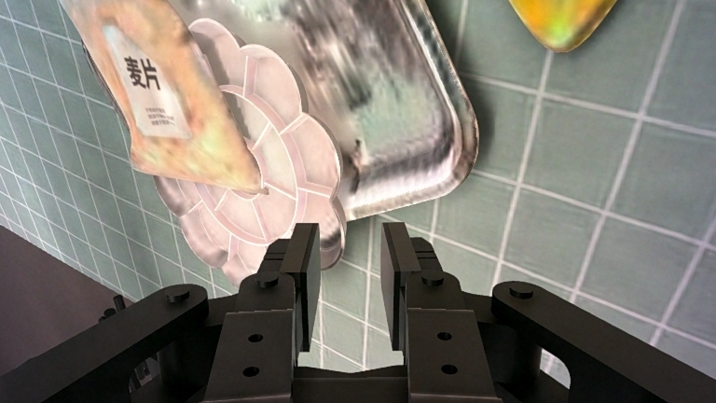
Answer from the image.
range to pixel (698, 66) - 181 millimetres.
range to pixel (156, 29) - 288 millimetres.
range to pixel (50, 76) - 430 millimetres.
range to pixel (656, 177) - 206 millimetres.
range to pixel (71, 165) - 487 millimetres.
range to pixel (646, 321) - 238 millimetres.
